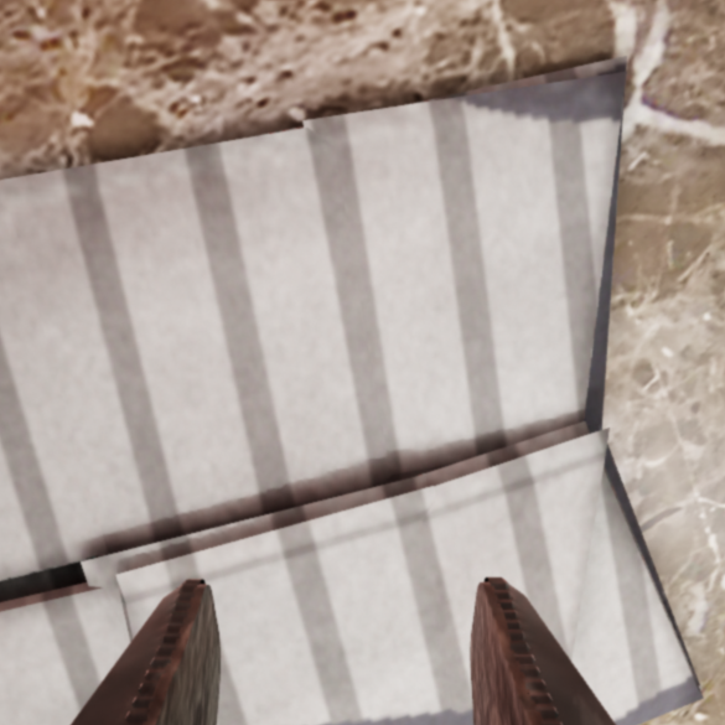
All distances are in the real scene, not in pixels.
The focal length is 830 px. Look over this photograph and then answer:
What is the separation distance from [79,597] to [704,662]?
16.9cm

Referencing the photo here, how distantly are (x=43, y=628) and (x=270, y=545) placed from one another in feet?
0.177

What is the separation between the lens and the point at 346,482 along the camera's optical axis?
7.64 inches

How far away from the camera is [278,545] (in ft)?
0.601

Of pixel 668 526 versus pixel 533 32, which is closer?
pixel 533 32

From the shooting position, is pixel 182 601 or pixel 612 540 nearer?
pixel 182 601

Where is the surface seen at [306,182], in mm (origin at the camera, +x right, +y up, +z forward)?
(-12, 39, 179)

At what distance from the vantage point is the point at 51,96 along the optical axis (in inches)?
6.94

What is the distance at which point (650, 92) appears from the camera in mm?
197

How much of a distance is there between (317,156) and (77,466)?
8.6 cm

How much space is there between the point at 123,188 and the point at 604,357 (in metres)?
0.118

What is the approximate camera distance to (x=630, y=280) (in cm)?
20.6

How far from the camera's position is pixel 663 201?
0.203 m

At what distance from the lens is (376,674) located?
0.195m

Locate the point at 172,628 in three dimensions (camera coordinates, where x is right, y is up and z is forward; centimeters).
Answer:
(-2.0, -2.8, 8.8)

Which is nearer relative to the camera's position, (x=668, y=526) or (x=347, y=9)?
(x=347, y=9)

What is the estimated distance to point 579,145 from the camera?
18.7cm

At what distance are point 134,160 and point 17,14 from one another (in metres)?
0.038

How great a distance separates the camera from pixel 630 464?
0.216 meters

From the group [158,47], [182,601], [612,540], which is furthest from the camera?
[612,540]

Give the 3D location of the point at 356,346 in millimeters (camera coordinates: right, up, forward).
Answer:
(-1, 4, 188)

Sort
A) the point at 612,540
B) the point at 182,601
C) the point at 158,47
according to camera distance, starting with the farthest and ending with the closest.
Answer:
the point at 612,540 → the point at 158,47 → the point at 182,601
